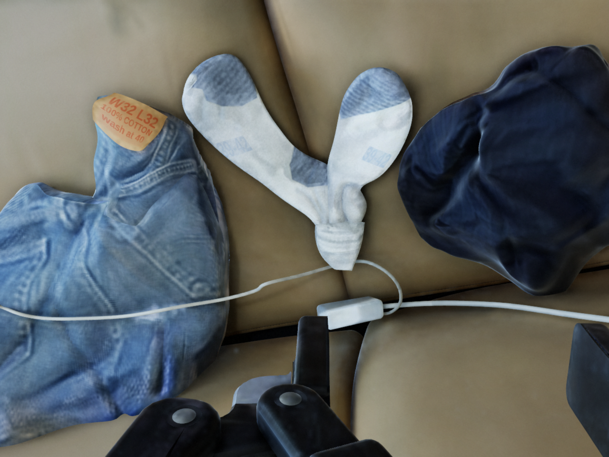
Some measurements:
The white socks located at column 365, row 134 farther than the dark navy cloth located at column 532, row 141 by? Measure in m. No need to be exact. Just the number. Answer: 0.13
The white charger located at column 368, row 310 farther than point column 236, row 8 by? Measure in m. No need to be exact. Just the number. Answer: 0.11
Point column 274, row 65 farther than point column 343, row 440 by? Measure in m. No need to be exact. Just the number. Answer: 0.62
